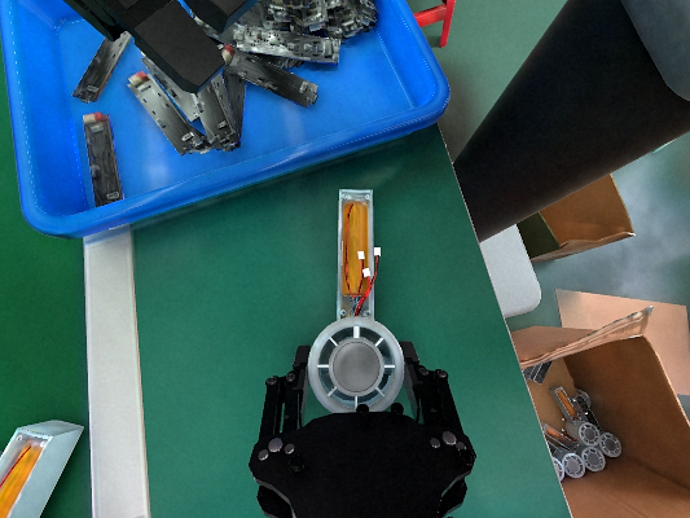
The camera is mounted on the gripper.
The circuit board near column 105, row 187 lies at a distance from the dark flat strip near column 234, row 97 of about 13.4 cm.
The dark rectangular strip near column 304, row 93 lies at a distance from the fan near column 580, row 431 of about 105.2 cm.
Pixel column 48, row 363 lies at a distance from pixel column 574, row 337 of about 98.0 cm.
Pixel column 651, row 23 lies at a distance from pixel column 554, row 49 of about 6.9 cm.
